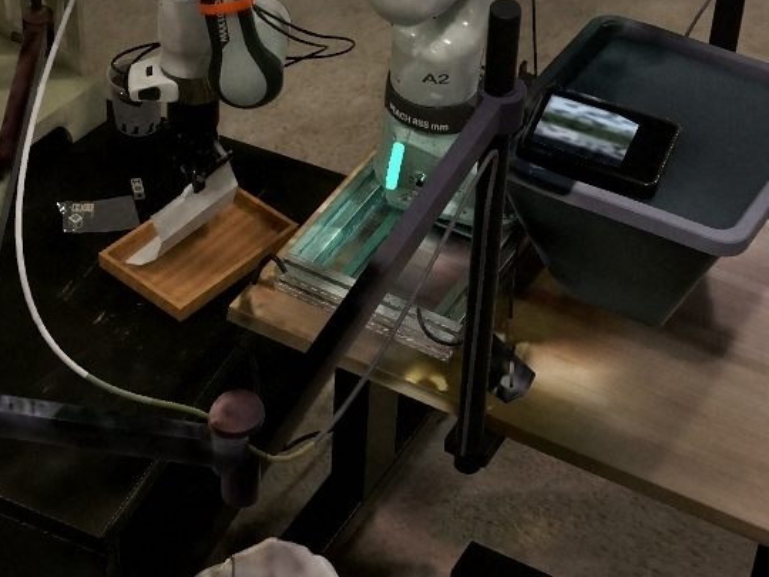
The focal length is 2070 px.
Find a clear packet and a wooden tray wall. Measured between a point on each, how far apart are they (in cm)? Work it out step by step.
Clear packet: at (86, 212), depth: about 312.5 cm
Wooden tray wall: at (110, 265), depth: about 303.8 cm
Difference across the image: about 9.0 cm
Depth difference = 312.5 - 303.8 = 8.7 cm
Total distance = sqrt(difference across the image^2 + depth difference^2) = sqrt(9.0^2 + 8.7^2) = 12.5 cm
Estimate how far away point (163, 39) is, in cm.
279.0
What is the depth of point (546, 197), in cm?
240.4
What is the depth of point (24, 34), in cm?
203.5
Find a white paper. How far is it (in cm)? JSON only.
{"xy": [171, 221], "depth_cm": 297.2}
